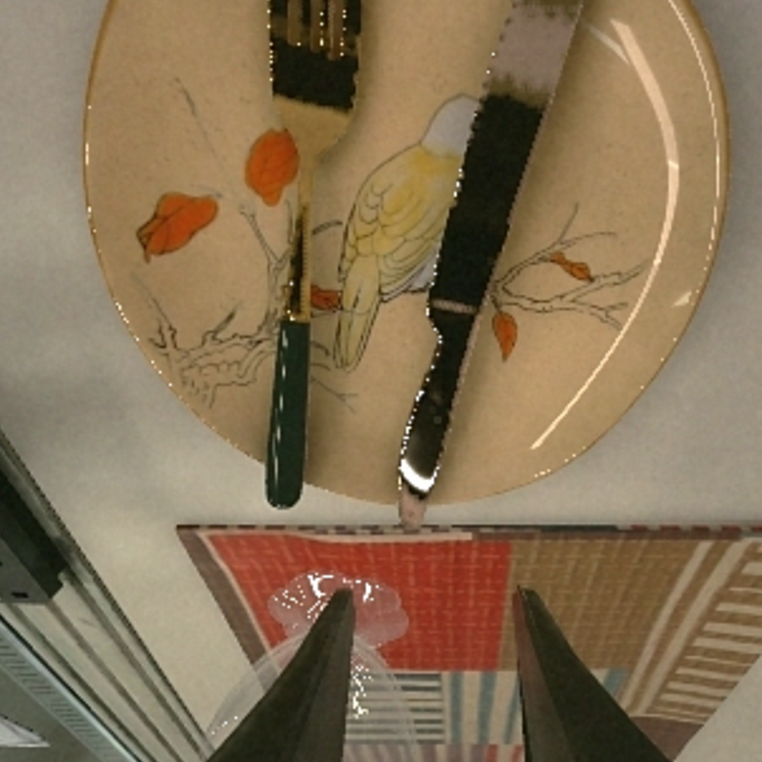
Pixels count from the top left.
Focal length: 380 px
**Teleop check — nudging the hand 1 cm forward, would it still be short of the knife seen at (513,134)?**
yes

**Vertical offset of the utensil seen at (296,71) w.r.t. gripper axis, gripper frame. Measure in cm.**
up: 15.8 cm

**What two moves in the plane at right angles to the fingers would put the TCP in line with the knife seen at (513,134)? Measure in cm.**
right: 2.1 cm / up: 13.8 cm

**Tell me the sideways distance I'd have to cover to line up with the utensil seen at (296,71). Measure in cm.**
left: 3.9 cm

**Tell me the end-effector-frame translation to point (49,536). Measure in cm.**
left: 23.6 cm / down: 3.9 cm / forward: 11.9 cm

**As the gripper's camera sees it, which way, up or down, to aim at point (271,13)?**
up

